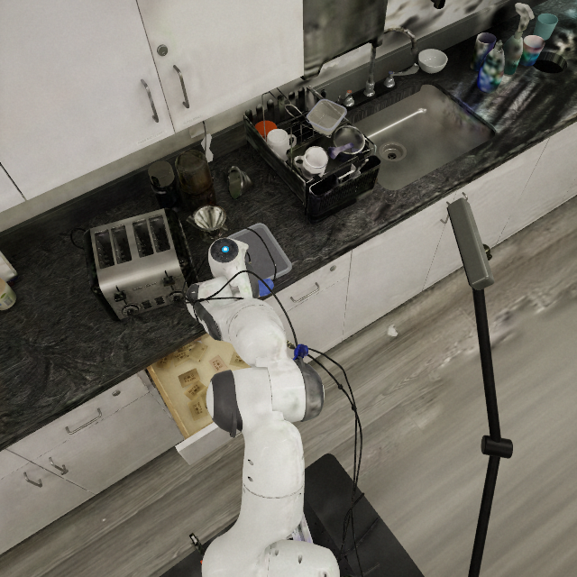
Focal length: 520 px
What distance is the toaster near (132, 276) from the camera at (meters)?
That's 1.44m.

Guess how far point (284, 455) is from the lens. I need it in meters.
Roughly 0.86m from the viewpoint.

please estimate depth for the clear food tub near (331, 110)
I need it in meters.
Approximately 1.64m.

From the camera, how far is the dark brown container near (198, 172) (meters)?
Approximately 1.63m.

How far is the cabinet door near (19, 494) from me, looking through this camera (meters)?
1.68m.

How far does point (25, 370) lie from the point of view of this shot (meters)?
Depth: 1.50m.

